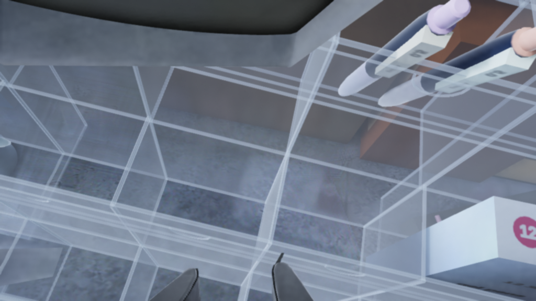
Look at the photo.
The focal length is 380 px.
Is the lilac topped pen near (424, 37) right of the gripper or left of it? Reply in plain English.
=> For the lilac topped pen near (424, 37), it's right.
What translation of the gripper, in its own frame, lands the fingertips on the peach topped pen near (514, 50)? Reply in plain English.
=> Go 8.4 cm to the right, 6.1 cm up and 3.2 cm forward.
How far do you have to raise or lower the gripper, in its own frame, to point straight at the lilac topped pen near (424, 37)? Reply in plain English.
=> Go 6.5 cm up.
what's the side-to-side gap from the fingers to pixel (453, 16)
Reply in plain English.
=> Estimate: 6.0 cm to the right.
